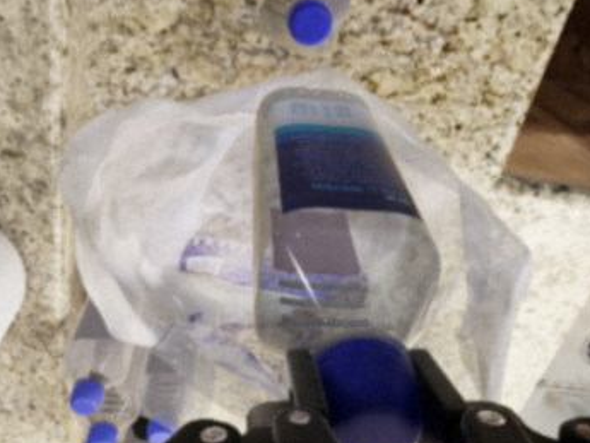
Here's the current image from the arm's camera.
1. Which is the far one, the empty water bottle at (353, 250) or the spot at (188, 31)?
The spot at (188, 31).
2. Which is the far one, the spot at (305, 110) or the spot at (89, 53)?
The spot at (89, 53).
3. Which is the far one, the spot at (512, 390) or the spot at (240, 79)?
The spot at (512, 390).
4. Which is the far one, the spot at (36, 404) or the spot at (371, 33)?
The spot at (36, 404).
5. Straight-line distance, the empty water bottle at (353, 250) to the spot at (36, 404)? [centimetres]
Roughly 59.5 centimeters.
